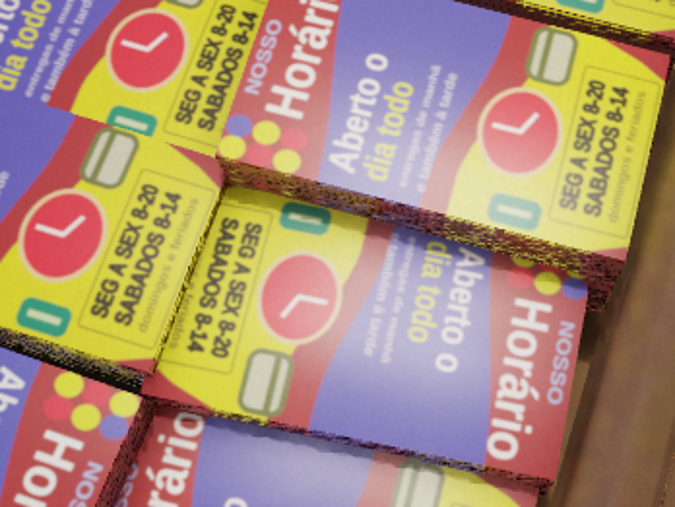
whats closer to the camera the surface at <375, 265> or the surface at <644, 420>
the surface at <644, 420>

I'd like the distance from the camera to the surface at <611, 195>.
~24.2 cm

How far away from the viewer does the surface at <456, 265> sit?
~25.4 cm

